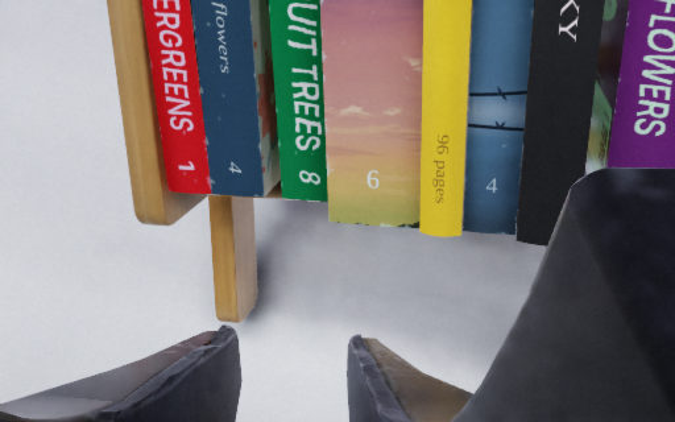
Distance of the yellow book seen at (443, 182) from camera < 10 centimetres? no
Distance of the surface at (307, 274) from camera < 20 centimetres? no
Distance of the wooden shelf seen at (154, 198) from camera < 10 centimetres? no
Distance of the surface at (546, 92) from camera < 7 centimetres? no
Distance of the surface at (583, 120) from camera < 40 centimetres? yes
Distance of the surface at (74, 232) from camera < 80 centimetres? yes
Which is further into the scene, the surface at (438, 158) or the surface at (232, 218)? surface at (232, 218)
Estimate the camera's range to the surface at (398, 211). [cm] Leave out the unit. 20.3
